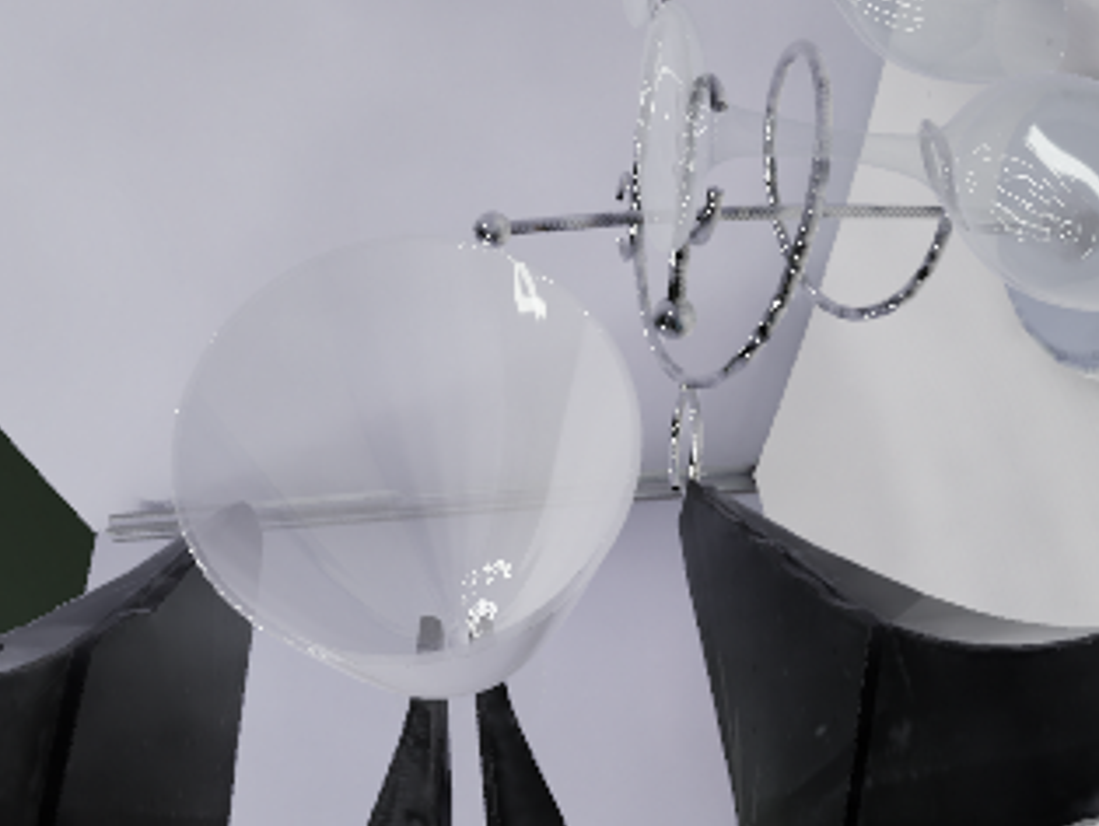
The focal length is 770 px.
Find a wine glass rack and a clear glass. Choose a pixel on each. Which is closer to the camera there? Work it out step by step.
Wine glass rack: at (670, 320), depth: about 22.4 cm
Clear glass: at (337, 404), depth: about 12.3 cm
Comparison: 12.3 < 22.4
Closer: clear glass
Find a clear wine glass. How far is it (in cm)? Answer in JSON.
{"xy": [995, 33], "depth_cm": 22.0}
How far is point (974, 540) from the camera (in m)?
0.436
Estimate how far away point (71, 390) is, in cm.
78.2
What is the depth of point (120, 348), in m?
0.733
